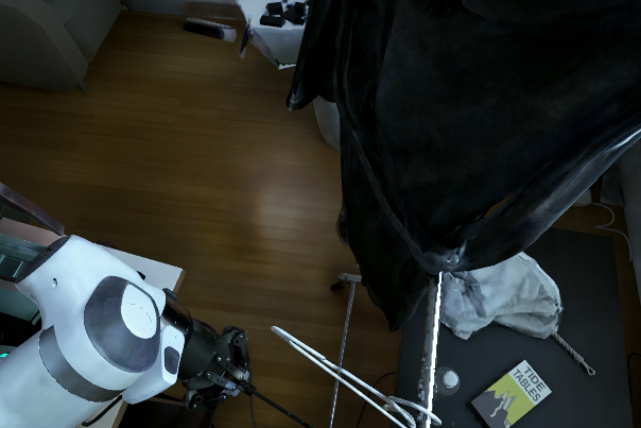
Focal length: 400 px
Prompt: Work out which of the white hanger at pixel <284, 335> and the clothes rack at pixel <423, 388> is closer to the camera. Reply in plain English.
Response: The clothes rack, I think.

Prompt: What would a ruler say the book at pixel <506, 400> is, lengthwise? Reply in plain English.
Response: Estimated 7.0 in.

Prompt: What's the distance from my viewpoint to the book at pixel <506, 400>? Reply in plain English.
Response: That's 37.4 in.

